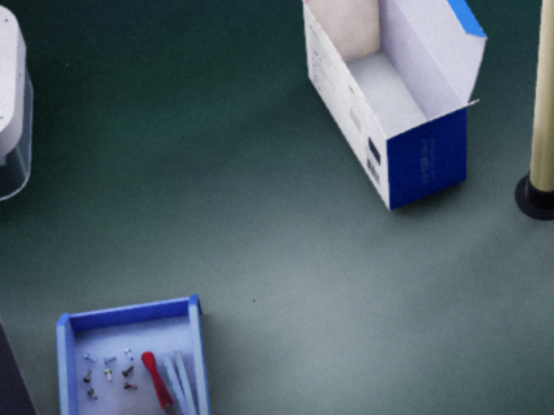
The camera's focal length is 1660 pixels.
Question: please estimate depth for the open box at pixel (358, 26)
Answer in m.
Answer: Roughly 1.50m

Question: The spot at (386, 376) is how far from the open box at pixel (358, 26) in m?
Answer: Roughly 0.34m

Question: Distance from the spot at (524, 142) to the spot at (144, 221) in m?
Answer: Roughly 0.34m

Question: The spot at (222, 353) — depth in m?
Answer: Roughly 1.36m

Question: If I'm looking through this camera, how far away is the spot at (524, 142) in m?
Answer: Roughly 1.46m

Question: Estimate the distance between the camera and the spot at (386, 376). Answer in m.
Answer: Roughly 1.33m

